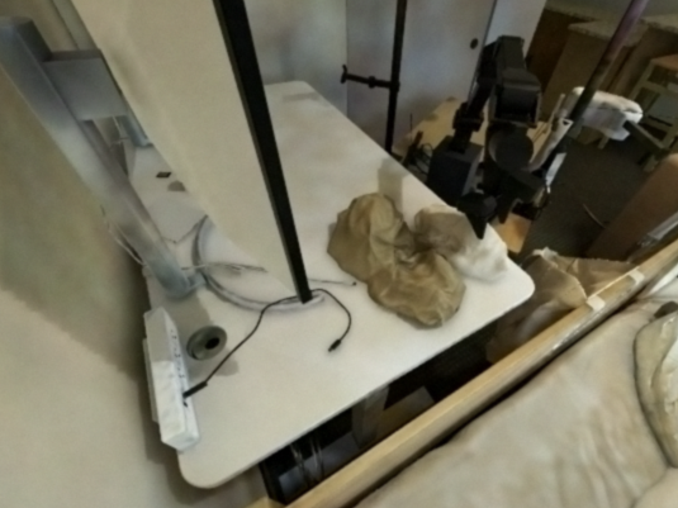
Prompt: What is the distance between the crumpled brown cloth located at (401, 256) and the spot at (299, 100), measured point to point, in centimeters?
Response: 95.2 cm

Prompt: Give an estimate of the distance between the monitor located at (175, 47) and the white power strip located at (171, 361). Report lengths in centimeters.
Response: 41.3 cm

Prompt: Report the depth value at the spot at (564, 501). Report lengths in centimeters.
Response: 61.1 cm

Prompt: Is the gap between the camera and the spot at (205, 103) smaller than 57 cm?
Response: yes

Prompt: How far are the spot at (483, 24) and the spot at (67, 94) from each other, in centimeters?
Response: 229.7 cm

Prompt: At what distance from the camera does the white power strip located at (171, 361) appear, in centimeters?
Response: 48.4 cm

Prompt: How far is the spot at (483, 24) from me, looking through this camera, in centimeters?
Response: 188.7 cm

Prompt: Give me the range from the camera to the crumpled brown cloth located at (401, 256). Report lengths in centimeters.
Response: 64.4 cm

